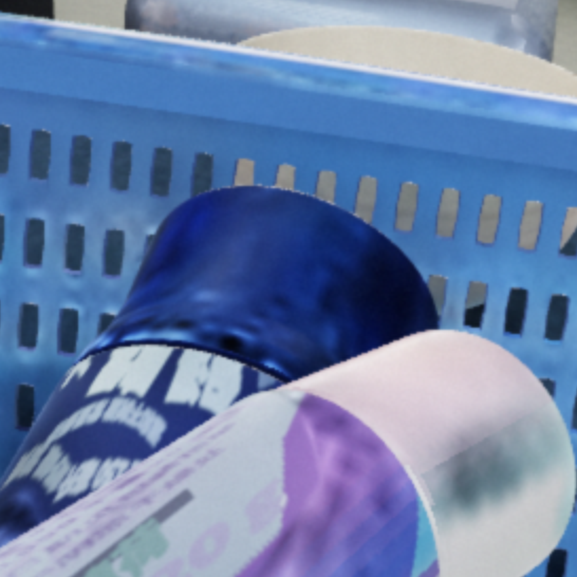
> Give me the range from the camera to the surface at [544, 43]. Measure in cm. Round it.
58
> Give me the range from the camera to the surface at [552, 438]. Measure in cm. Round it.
14
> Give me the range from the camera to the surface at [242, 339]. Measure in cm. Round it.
16
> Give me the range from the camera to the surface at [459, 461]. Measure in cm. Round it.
12
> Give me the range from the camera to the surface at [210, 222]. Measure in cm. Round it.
18
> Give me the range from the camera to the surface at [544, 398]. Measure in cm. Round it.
14
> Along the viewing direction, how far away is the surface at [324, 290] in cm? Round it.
17
